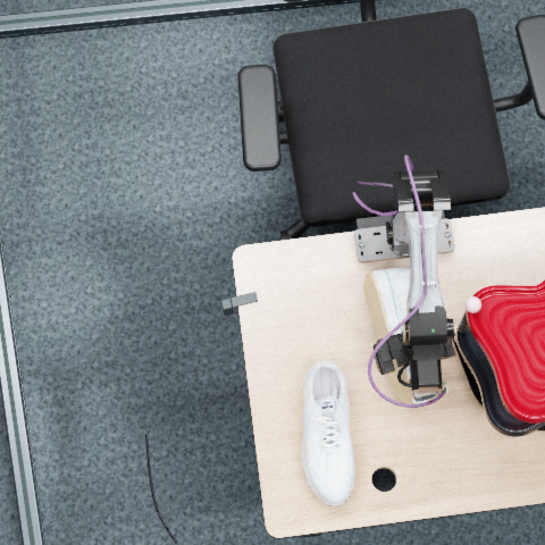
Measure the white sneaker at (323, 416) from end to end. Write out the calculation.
True span ≈ 28.1 cm
Opposite edges: (319, 361), (332, 506)
Span in pixels = √((332 - 319)² + (506 - 361)²) = 146 px
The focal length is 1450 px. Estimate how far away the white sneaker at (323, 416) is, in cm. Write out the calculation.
Distance = focal length · true span / span in pixels = 1450 · 28.1 / 146 = 279.1 cm
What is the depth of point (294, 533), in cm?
281.4
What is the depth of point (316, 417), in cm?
277.5
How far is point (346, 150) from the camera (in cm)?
318.2
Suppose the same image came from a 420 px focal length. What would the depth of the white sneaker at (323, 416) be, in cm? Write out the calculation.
Distance = focal length · true span / span in pixels = 420 · 28.1 / 146 = 80.8 cm
